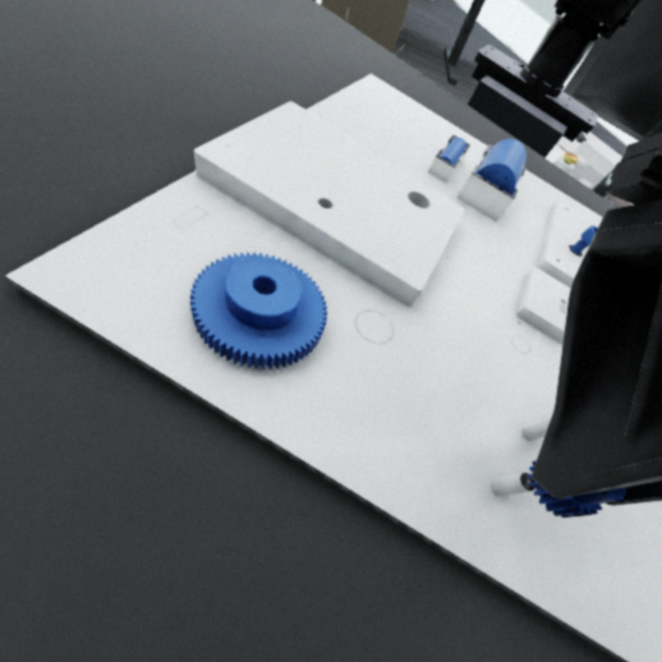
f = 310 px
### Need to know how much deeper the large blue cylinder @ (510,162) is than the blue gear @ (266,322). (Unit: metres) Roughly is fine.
0.13

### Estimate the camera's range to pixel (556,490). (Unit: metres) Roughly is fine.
0.10

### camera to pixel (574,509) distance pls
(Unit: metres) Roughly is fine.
0.10

